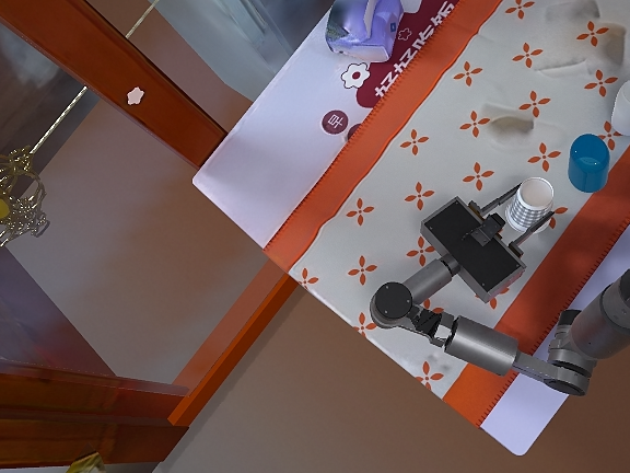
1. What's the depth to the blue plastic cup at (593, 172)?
94 cm
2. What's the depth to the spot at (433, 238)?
94 cm
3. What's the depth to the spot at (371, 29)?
122 cm
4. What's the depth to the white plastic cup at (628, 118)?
97 cm
